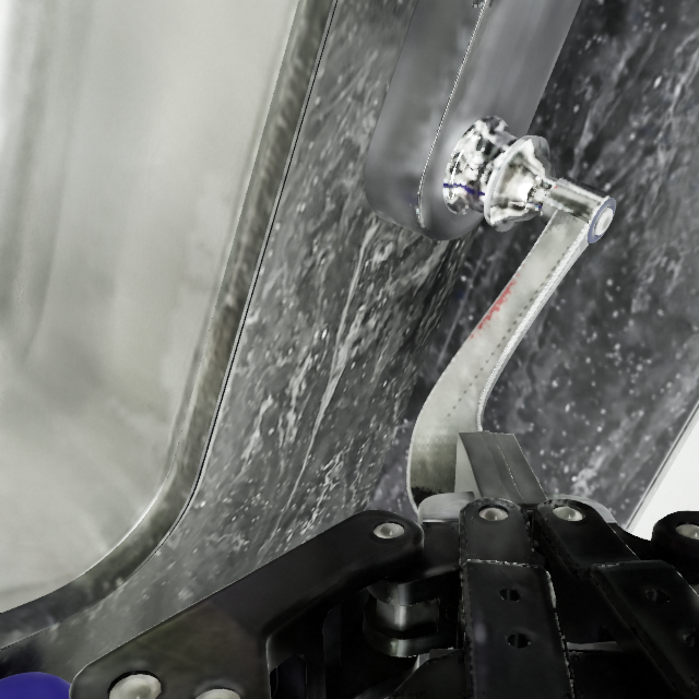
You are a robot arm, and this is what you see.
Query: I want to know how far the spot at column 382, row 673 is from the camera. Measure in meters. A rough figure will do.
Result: The camera is 0.12 m from the spot at column 382, row 673.
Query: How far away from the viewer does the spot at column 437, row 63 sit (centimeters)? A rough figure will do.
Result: About 20 cm from the camera.
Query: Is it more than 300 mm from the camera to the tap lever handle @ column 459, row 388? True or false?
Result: false
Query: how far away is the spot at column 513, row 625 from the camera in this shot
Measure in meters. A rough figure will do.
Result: I'd estimate 0.09 m.
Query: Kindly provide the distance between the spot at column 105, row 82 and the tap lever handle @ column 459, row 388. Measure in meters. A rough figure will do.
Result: 0.16 m
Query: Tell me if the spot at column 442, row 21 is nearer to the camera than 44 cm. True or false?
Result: true
